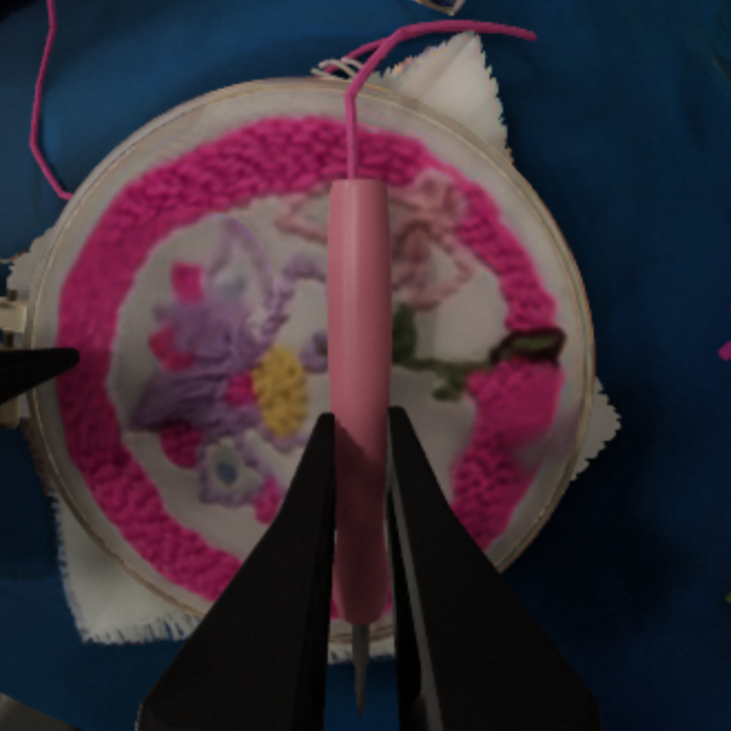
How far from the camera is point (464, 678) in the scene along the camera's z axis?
2.60 inches

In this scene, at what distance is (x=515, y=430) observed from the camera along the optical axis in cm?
15.9

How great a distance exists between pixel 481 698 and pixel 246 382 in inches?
4.49

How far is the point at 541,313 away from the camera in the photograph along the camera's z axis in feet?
0.497

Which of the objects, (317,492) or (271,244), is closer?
(317,492)

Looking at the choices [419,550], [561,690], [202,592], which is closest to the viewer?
[561,690]

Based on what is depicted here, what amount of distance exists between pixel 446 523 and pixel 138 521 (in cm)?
11.1

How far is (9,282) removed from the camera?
6.42 inches

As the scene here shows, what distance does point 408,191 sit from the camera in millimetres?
145

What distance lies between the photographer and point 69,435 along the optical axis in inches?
6.35

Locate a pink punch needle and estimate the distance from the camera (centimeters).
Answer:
[359,246], 11.7 centimeters

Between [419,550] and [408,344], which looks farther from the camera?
[408,344]

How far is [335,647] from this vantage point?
0.184m

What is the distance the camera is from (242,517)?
0.555 ft

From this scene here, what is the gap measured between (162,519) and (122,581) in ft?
0.121

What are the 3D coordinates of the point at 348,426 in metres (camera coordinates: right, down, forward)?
(-0.003, 0.012, 0.124)

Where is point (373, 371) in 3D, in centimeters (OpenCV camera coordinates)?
(0.2, 0.1, 12.2)
